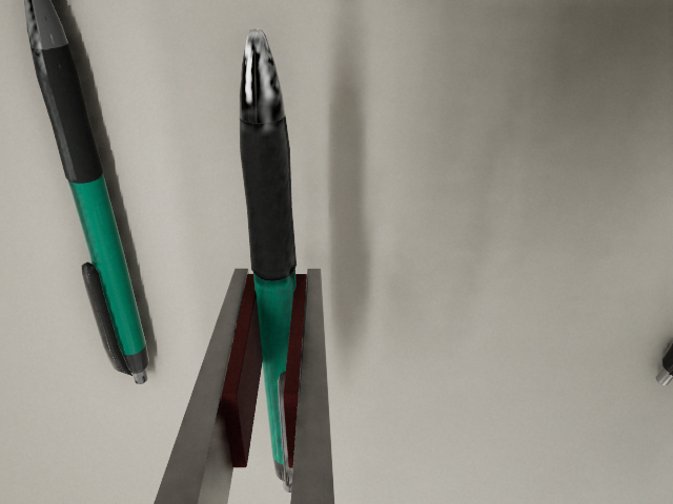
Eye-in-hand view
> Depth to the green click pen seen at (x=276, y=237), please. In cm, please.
Around 12.9 cm.
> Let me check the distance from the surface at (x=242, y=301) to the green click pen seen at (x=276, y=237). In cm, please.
Around 2.0 cm.
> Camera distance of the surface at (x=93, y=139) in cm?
Around 16.8 cm.
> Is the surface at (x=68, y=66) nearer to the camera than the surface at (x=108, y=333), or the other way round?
The surface at (x=68, y=66).
